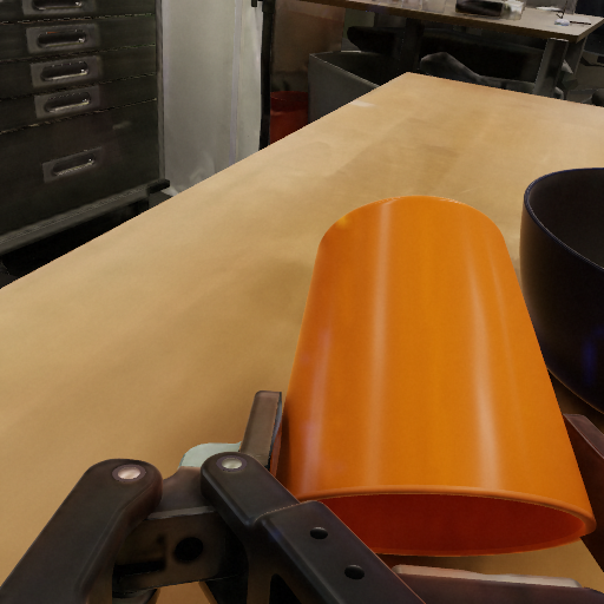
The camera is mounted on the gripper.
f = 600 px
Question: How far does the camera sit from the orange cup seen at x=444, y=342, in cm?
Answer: 13.2 centimeters

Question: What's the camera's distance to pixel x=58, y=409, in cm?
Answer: 21.6 centimeters

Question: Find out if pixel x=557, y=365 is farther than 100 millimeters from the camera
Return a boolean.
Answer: true

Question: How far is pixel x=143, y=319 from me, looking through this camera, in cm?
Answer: 27.0 centimeters

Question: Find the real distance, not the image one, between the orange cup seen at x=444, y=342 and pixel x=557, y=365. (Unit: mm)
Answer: 137 millimeters

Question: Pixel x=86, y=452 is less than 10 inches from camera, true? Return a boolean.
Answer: true

